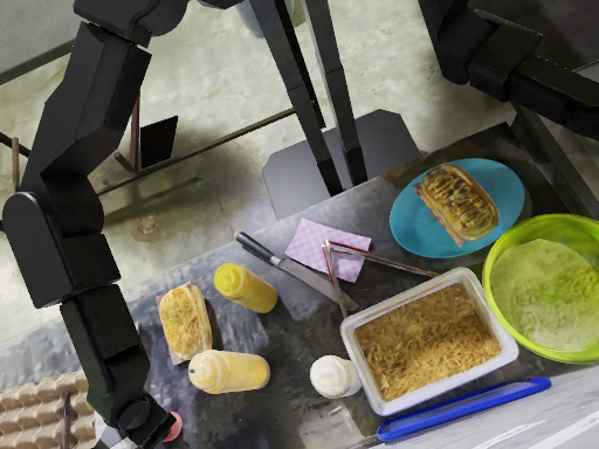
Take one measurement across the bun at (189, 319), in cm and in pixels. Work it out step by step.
True span ≈ 10.0 cm
Endpoints: (163, 327), (208, 315)
Span in pixels = sqrt((208 - 163)^2 + (327 - 315)^2) = 47 px
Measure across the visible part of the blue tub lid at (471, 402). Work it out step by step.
True span ≈ 28.0 cm
Endpoints: (376, 433), (549, 378)
Span in pixels = sqrt((549 - 376)^2 + (433 - 378)^2) = 182 px
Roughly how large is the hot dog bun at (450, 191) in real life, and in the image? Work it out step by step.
True span ≈ 17.1 cm
Endpoints: (432, 168), (484, 235)
Span in pixels = sqrt((484 - 432)^2 + (235 - 168)^2) = 85 px
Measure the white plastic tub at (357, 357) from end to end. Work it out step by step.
True span ≈ 25.7 cm
Endpoints: (357, 373), (491, 312)
Span in pixels = sqrt((491 - 357)^2 + (373 - 312)^2) = 147 px
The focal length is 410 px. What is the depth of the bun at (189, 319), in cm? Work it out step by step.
Depth = focal length * true span / span in pixels = 410 * 10.0 / 47 = 87.2 cm
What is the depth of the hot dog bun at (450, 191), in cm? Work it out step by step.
Depth = focal length * true span / span in pixels = 410 * 17.1 / 85 = 82.5 cm
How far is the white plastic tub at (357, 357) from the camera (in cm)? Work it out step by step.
Depth = focal length * true span / span in pixels = 410 * 25.7 / 147 = 71.7 cm
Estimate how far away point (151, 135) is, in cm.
203.8
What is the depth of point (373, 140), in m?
1.64
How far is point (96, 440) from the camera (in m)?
0.84
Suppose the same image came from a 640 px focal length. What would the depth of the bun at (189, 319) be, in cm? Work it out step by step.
Depth = focal length * true span / span in pixels = 640 * 10.0 / 47 = 136.2 cm
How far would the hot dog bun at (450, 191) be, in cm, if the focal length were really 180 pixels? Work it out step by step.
Depth = focal length * true span / span in pixels = 180 * 17.1 / 85 = 36.2 cm
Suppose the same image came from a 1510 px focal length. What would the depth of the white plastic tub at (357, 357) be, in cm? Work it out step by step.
Depth = focal length * true span / span in pixels = 1510 * 25.7 / 147 = 264.0 cm
